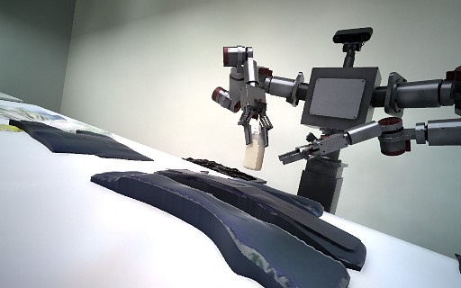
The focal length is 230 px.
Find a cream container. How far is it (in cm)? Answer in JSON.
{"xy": [252, 157], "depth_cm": 71.3}
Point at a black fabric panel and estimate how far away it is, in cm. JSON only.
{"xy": [331, 231], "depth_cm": 46.9}
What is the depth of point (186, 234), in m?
0.39
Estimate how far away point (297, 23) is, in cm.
208.5
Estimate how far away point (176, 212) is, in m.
0.44
